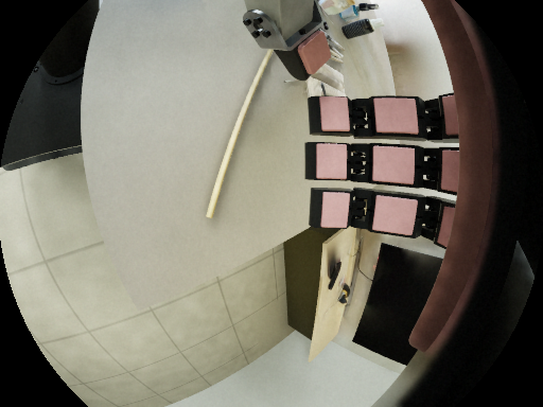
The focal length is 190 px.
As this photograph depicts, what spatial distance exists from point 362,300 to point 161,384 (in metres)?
1.723

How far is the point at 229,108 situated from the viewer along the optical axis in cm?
15.1

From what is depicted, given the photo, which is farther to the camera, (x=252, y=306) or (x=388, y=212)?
(x=252, y=306)

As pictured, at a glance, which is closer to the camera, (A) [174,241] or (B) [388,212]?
(B) [388,212]

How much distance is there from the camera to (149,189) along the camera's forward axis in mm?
119

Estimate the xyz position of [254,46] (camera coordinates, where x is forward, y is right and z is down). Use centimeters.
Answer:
(15.0, -1.8, -16.6)

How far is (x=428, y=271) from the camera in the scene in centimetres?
69.4

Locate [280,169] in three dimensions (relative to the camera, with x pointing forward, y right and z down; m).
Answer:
(0.204, 0.010, -0.038)

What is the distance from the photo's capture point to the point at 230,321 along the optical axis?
1.159 m

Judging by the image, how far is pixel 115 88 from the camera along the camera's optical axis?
0.084 meters

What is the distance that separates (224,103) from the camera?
146 millimetres

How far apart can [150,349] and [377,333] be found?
151.9 cm

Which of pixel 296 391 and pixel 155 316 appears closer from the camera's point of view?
pixel 155 316

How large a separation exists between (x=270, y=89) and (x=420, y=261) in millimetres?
1040

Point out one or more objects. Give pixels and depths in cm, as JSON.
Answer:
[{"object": "thin tan stick", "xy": [249, 95], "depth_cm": 15.5}]

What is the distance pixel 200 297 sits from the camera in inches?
38.60

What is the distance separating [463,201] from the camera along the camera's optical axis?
0.010m

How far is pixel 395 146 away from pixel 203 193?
0.489ft
